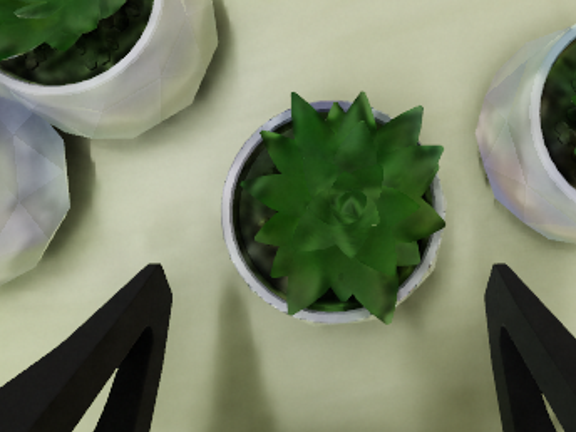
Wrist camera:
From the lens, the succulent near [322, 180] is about one hundred eighteen millimetres away.
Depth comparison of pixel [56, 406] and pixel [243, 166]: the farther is pixel [243, 166].
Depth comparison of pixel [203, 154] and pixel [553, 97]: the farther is pixel [203, 154].
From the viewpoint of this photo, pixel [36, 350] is one hundred eighty-two millimetres away.
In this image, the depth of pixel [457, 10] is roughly one hundred sixty-nine millimetres.
